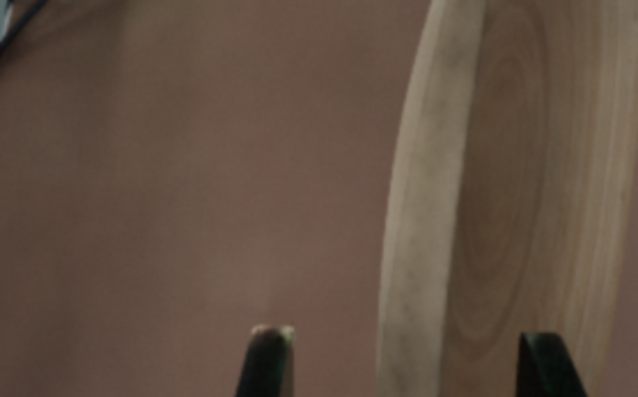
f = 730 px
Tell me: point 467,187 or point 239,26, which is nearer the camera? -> Point 467,187
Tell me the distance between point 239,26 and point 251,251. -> 19.4cm
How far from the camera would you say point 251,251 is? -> 58.6cm
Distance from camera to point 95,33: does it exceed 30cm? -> Yes
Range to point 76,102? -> 69.0cm
